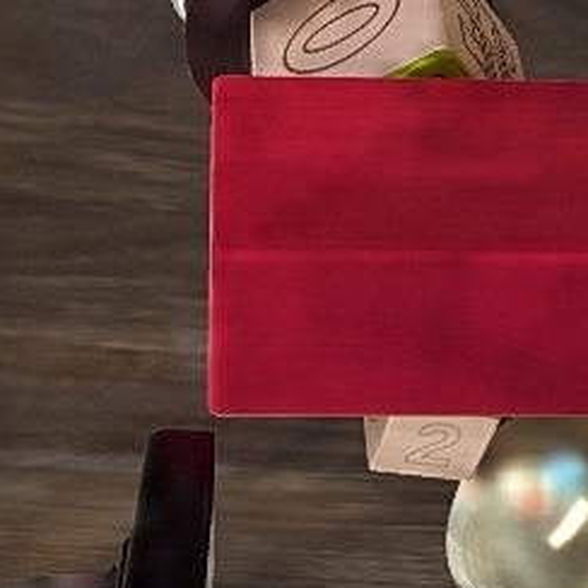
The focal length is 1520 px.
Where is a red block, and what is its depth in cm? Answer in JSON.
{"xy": [533, 225], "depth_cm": 16.5}
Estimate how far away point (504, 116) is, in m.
0.179
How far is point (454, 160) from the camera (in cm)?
17.2
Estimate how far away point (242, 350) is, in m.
0.171
